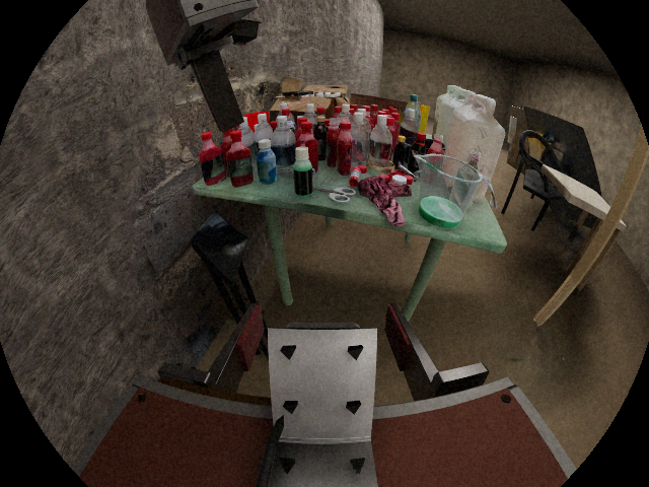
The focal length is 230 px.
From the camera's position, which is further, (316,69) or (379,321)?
(316,69)

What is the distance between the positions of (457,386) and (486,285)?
156.0cm

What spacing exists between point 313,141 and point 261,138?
0.171m

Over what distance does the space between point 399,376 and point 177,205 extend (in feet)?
3.661

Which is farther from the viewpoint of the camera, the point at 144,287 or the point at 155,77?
the point at 144,287

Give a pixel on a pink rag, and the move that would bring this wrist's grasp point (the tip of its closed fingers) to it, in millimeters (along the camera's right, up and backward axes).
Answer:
(373, 190), offset (120, 180, -395)

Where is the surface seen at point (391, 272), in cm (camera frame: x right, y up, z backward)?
(40.8, -17.5, -136.7)

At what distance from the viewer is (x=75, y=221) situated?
32.7 centimetres

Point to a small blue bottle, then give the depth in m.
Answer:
(263, 164), 0.590 m

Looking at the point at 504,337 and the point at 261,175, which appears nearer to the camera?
the point at 261,175

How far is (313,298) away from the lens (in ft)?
4.030

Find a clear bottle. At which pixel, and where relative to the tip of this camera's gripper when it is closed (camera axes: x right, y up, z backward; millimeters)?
(379, 139), offset (159, 350, -462)

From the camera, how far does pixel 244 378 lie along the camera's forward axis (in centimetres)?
87.7

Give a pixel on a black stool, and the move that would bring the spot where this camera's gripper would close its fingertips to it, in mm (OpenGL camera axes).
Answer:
(216,255), offset (-281, 21, -413)

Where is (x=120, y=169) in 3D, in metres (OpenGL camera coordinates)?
(-0.536, 0.193, -0.425)

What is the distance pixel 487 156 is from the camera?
1.576ft

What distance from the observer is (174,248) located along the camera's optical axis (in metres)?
0.701

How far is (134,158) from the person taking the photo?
1.502 feet

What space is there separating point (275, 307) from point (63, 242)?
1009 millimetres

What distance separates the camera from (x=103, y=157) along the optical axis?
0.365m

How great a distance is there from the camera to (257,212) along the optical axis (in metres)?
1.190
